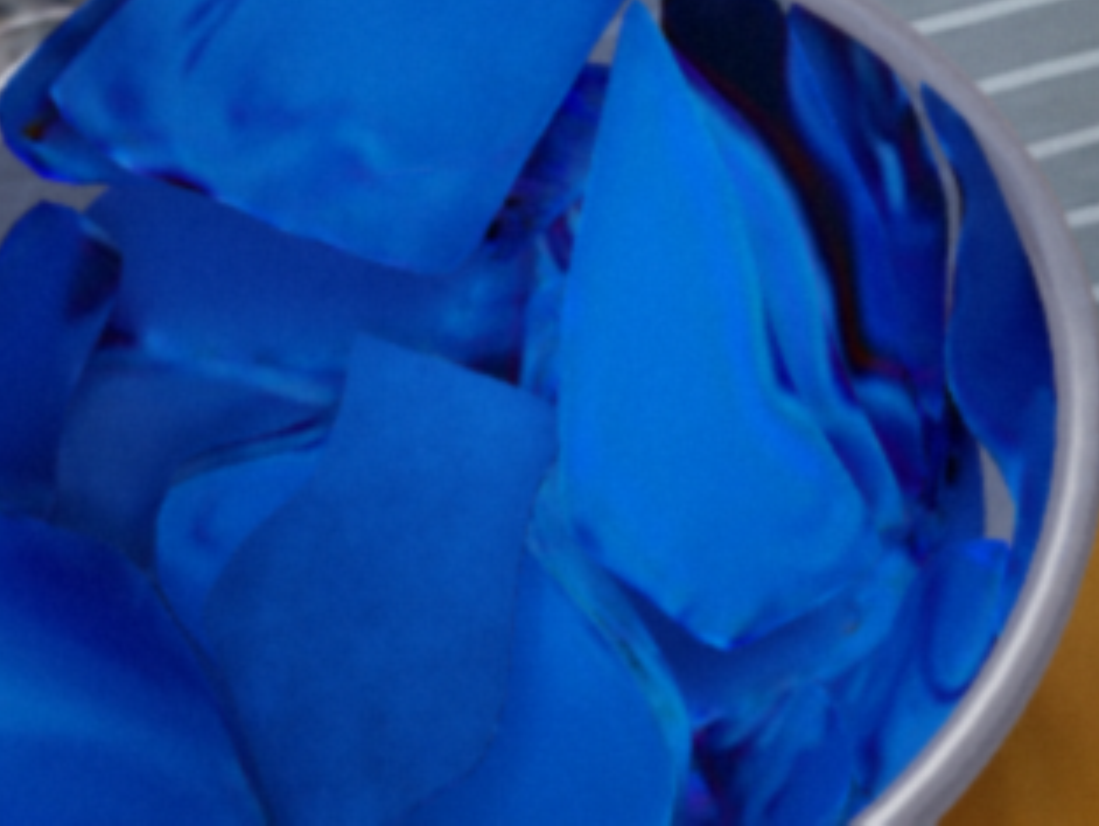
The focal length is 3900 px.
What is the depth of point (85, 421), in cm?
75.2
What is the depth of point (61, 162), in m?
0.737
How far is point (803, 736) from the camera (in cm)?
70.2
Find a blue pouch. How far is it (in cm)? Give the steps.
Location: (316, 642)
Opposite edges: (235, 550), (510, 642)
Apparent size = √((510 - 235)² + (642 - 550)²) = 290 px
Physical size ≈ 5.5 cm
Depth = focal length · physical size / apparent size = 3900 · 5.5 / 290 = 74.0 cm
